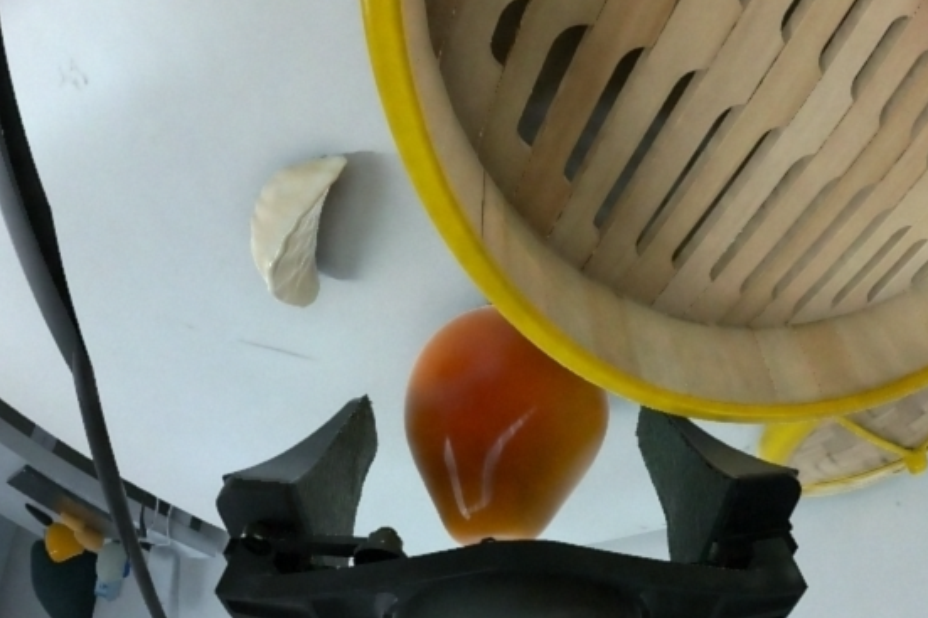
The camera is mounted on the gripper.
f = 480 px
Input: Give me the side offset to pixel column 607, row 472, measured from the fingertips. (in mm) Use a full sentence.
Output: With respect to the gripper tips, the lateral displacement of pixel column 607, row 472 is 69 millimeters to the right.
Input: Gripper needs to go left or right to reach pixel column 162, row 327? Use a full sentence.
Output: In the photo, pixel column 162, row 327 is found to the left of the gripper.
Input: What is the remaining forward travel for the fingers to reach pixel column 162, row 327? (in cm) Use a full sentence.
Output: Along where the gripper points, the separation between its tips and pixel column 162, row 327 is 3.8 centimeters.
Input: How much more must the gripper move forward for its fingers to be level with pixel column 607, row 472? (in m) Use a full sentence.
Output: Only counting the approach direction, pixel column 607, row 472 is forward of the fingertip plane by 0.091 meters.
